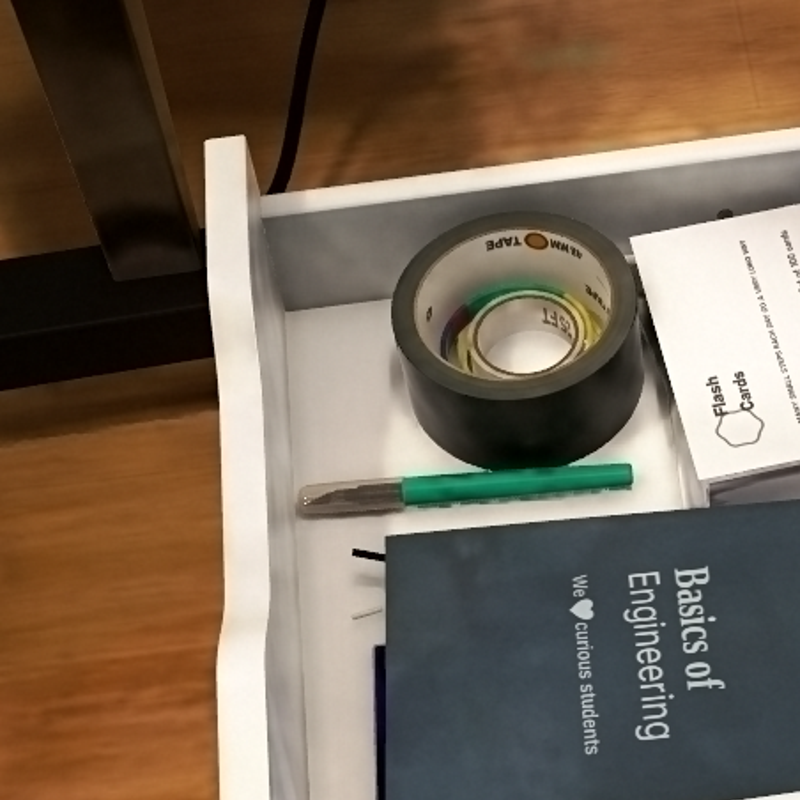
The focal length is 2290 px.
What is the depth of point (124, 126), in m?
1.347
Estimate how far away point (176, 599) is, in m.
1.493
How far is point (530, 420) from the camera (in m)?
0.896
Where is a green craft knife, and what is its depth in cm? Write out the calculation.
Position in the image: (416, 496)
Endpoints: (405, 491), (633, 474)
Apparent span = √((633 - 405)² + (491 - 474)²) = 229 px
True span ≈ 9.0 cm
Distance from the camera = focal length × true span / apparent span = 2290 × 9.0 / 229 = 90.0 cm
